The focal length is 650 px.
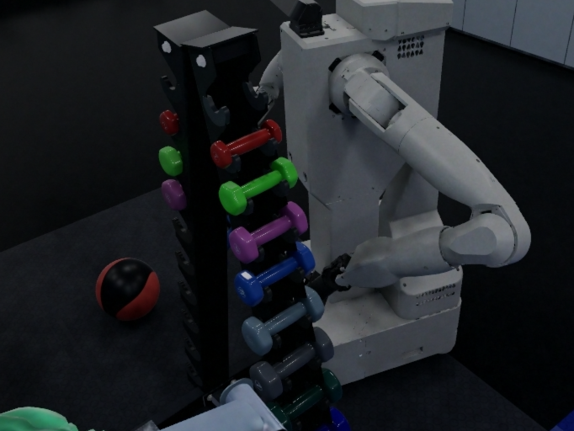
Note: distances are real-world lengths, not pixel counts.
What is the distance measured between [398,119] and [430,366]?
1.026m

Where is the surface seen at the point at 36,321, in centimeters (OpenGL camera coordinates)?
(-92.6, -39.1, -240.2)

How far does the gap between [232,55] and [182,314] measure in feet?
3.019

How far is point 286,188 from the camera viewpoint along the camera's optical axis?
127.9cm

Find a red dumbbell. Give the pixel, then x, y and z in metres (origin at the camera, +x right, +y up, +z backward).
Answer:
(224, 161), at (-0.116, 0.101, -1.196)

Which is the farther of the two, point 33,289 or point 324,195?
point 33,289

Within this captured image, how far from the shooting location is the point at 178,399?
79.37 inches

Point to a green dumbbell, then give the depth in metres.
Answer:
[230,192], 1.214 metres

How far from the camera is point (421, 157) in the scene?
1.387 metres

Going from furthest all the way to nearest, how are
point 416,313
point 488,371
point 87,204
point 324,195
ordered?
point 87,204 > point 488,371 > point 416,313 > point 324,195

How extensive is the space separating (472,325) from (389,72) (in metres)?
1.057

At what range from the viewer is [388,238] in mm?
1542

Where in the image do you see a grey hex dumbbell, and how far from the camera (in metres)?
(266, 380), 1.409 metres

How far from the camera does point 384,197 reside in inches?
79.85

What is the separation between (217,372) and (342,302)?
0.446m

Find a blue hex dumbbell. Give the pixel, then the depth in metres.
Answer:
[302, 259], 1.373 metres

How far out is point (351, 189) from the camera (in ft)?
5.918

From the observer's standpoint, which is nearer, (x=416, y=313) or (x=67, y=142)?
(x=416, y=313)

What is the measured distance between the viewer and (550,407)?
1.977 metres

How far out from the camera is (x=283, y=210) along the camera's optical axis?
4.409 ft

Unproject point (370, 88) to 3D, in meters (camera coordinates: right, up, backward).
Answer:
(0.192, 0.291, -1.476)
